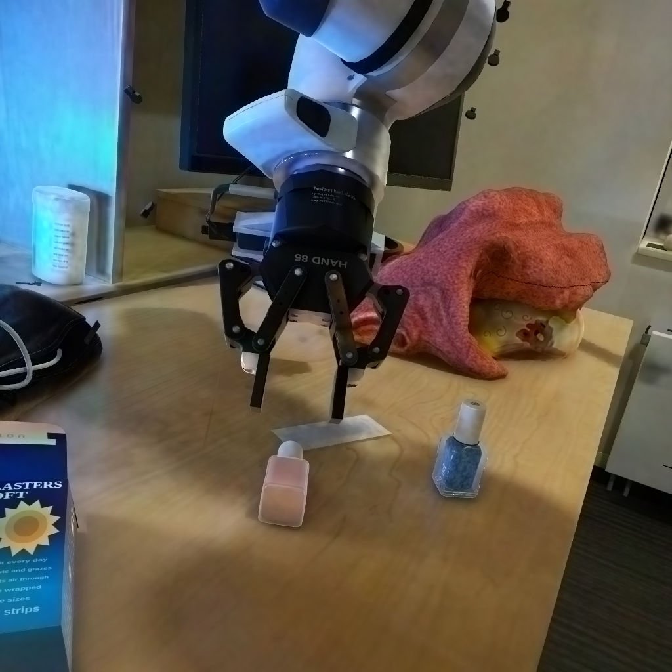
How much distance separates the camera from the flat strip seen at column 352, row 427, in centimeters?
~51.9 cm
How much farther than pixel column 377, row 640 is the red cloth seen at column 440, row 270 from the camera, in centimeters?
~36.5 cm
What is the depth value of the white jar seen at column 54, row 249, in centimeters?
~70.2 cm
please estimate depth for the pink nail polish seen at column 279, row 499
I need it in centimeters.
~37.9 cm
